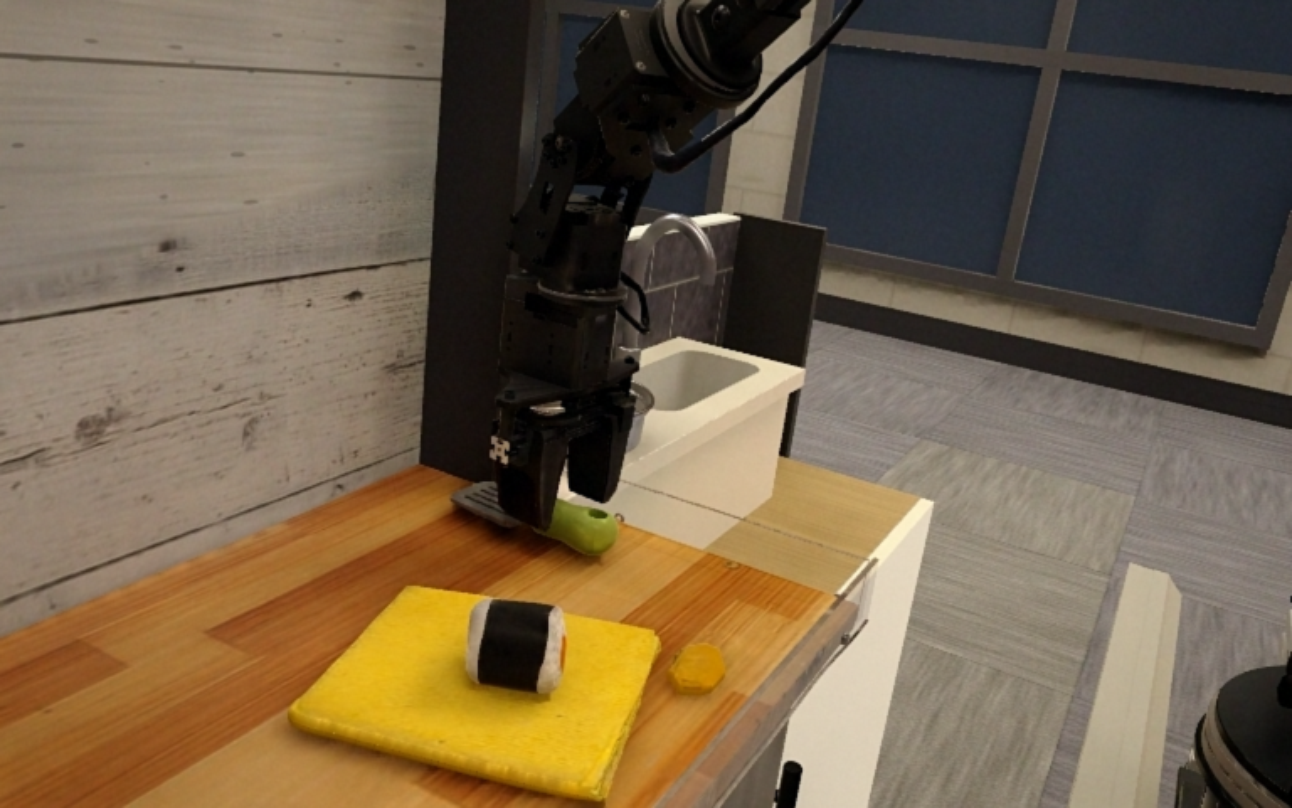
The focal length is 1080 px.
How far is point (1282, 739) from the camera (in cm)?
27.4
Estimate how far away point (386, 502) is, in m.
0.55
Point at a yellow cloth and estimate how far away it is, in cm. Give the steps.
Position in the image: (394, 677)
Opposite edges: (338, 658), (634, 718)
Apparent size = sqrt((634 - 338)^2 + (718 - 658)^2) = 302 px
Physical size: about 11.1 cm
Depth = focal length * physical size / apparent size = 1080 * 11.1 / 302 = 39.7 cm
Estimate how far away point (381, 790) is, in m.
0.34
